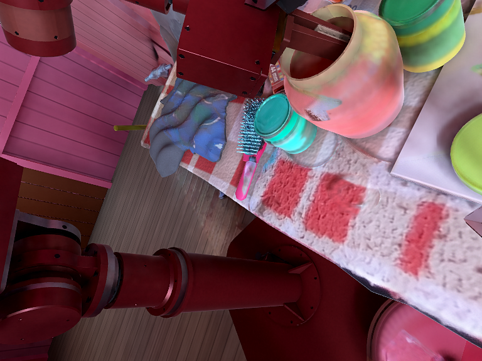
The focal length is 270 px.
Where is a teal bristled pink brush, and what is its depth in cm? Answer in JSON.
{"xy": [250, 146], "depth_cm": 43.9}
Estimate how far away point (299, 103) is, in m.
0.286
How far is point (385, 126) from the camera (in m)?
0.319
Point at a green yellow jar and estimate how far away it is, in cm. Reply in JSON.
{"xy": [443, 47], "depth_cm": 27.7}
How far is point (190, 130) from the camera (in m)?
0.577
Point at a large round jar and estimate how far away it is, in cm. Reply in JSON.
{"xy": [375, 88], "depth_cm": 24.9}
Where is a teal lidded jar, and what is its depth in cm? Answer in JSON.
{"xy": [299, 131], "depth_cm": 35.3}
